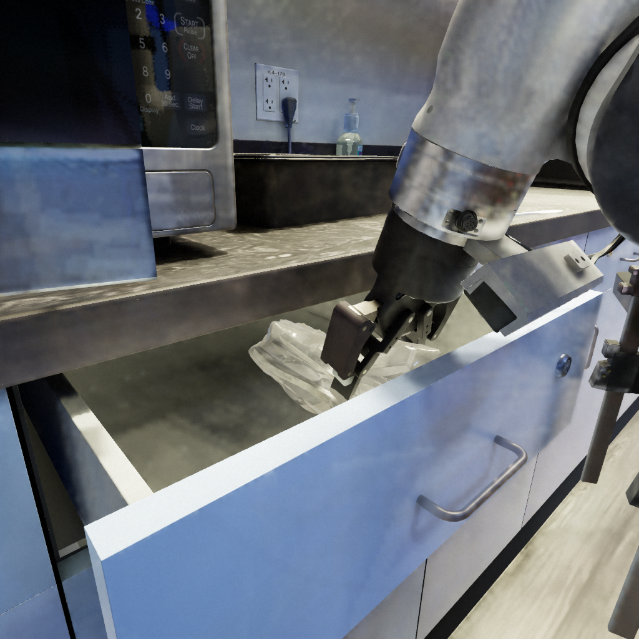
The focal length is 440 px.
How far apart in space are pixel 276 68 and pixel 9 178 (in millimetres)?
909

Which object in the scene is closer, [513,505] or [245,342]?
[245,342]

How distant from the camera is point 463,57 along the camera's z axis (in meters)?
0.242

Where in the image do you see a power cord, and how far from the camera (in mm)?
[289, 106], 979 mm

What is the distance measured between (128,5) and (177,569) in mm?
325

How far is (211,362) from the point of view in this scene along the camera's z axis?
0.566 metres

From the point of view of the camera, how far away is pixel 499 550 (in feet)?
3.274

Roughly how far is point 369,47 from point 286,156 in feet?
2.726

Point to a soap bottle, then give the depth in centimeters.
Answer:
(349, 145), 104.9 centimeters

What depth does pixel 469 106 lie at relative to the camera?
0.250m

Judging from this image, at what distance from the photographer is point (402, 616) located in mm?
728

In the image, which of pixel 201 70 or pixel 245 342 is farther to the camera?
pixel 245 342

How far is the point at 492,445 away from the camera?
1.168ft

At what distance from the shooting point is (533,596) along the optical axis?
1.016 meters

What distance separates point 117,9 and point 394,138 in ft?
3.904

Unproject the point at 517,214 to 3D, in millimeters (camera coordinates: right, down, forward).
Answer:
(295, -156, 664)

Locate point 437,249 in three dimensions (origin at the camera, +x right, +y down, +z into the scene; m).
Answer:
(0.078, -0.047, 0.297)

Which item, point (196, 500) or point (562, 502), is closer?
point (196, 500)

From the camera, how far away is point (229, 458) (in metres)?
0.195
